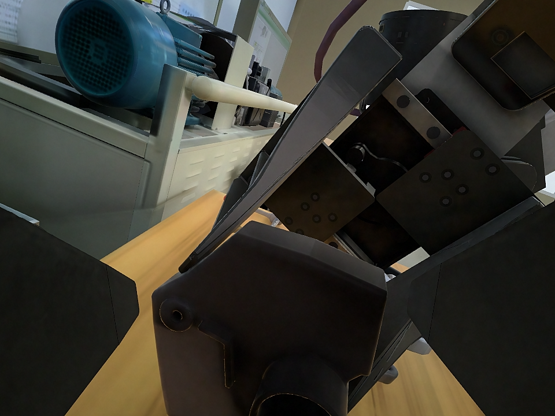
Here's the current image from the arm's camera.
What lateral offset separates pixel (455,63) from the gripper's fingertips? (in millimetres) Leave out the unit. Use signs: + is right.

82

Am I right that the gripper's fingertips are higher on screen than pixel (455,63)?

no

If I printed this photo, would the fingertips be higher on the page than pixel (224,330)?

yes

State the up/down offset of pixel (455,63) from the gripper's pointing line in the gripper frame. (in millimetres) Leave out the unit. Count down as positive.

-73

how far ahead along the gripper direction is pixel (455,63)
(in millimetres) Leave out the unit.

63

